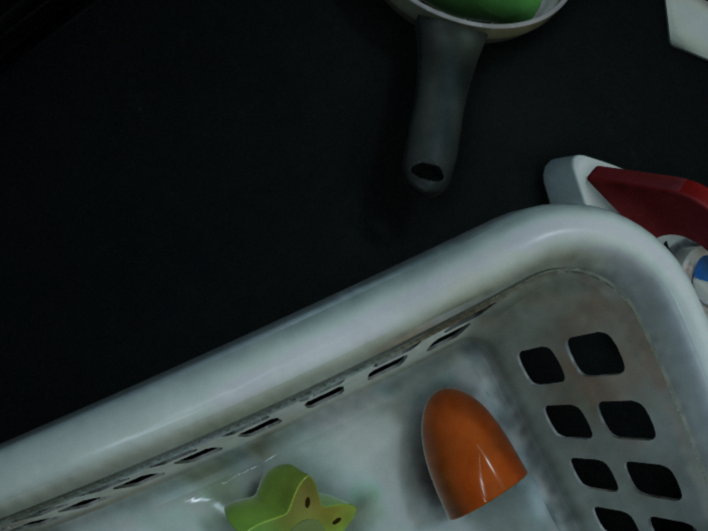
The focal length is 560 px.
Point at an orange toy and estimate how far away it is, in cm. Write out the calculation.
Position in the image: (451, 453)
Endpoints: (427, 466), (499, 425)
Span in pixels = sqrt((499 - 427)^2 + (466 - 425)^2) = 83 px
Real span: about 3.1 cm
Depth = focal length * real span / span in pixels = 560 * 3.1 / 83 = 20.9 cm
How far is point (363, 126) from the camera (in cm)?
25.9
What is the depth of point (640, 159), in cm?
28.4
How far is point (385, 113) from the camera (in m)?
0.26
